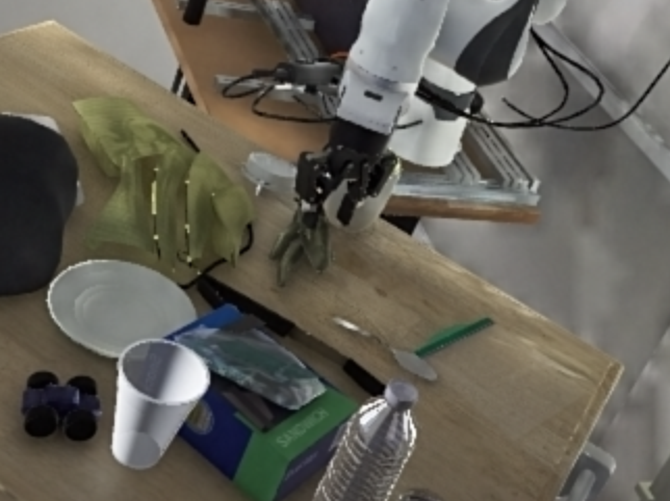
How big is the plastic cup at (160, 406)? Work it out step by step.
Real size ≈ 12.0 cm
Edge pixels: (156, 463), (166, 340)
Size in pixels = sqrt((166 - 156)^2 + (463 - 340)^2) = 123 px
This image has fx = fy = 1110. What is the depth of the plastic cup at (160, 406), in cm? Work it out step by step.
Depth = focal length * real size / size in pixels = 1110 * 12.0 / 123 = 108.3 cm
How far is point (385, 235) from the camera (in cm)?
162.0
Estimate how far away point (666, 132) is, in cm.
234.3
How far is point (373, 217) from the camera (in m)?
1.574
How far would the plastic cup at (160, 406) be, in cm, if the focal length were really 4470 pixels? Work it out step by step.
Depth = focal length * real size / size in pixels = 4470 * 12.0 / 123 = 436.1 cm
